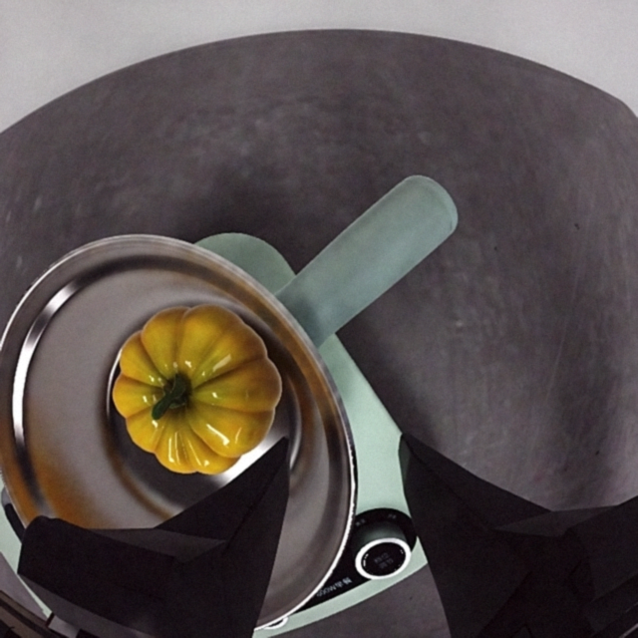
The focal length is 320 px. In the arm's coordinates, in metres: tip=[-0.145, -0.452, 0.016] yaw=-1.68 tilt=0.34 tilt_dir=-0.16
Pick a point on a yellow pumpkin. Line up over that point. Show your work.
Yellow pumpkin: at (197, 393)
Spot straight below the gripper: (332, 416)
Gap right in the image ≈ -0.058 m
Gap up in the image ≈ 0.019 m
Image right, in the arm's axes = (cos(yaw), sin(yaw)) = (cos(-1.68), sin(-1.68)) = (-0.109, -0.994)
Image up, in the arm's axes = (-sin(yaw), cos(yaw)) = (0.994, -0.109)
Move = gap right * image right + gap up * image up = -0.058 * (-0.109, -0.994) + 0.019 * (0.994, -0.109) = (0.025, 0.056) m
Goal = tip + move = (-0.145, -0.452) + (0.025, 0.056) = (-0.120, -0.396) m
Length of the move = sqrt(0.025^2 + 0.056^2) = 0.061 m
Lined up already (within 0.02 m)? 0.061 >= 0.02, so no
